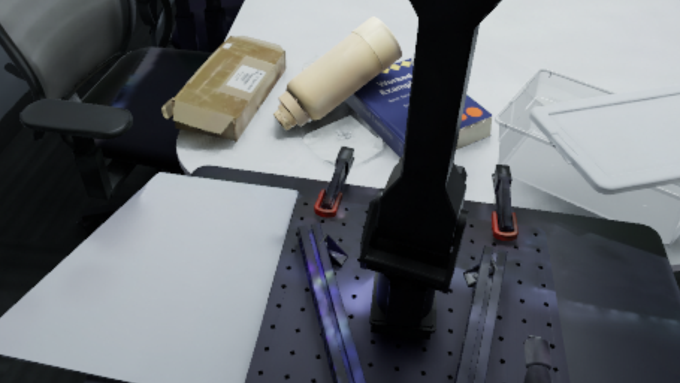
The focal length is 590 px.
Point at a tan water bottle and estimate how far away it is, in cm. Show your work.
Pixel: (354, 63)
Endpoints: (297, 104), (391, 33)
Size in the image = sqrt((391 - 297)**2 + (104 - 33)**2) = 118 px
Actual size ~ 21.2 cm
Depth = focal length * actual size / size in the image = 590 * 21.2 / 118 = 106.0 cm
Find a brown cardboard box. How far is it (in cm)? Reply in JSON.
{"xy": [227, 112], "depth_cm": 105.1}
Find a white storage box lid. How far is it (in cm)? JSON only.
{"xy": [640, 145], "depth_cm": 89.0}
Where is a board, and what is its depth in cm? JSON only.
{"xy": [198, 253], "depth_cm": 67.4}
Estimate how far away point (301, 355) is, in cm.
57.5
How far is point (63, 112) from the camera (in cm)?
125.9
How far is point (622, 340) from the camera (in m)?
0.616
